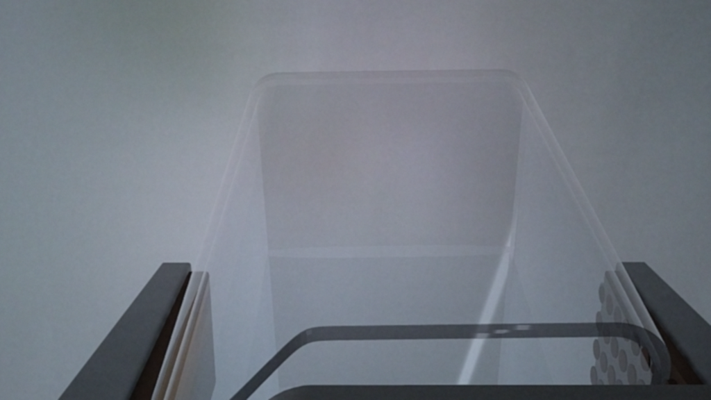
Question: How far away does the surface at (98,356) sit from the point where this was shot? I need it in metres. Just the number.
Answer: 0.102

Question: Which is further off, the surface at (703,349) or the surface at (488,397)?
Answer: surface at (703,349)

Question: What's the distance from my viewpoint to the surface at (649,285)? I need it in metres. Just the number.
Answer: 0.121

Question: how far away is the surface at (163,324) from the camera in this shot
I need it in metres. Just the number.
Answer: 0.111

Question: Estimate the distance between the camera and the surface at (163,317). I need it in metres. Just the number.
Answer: 0.112

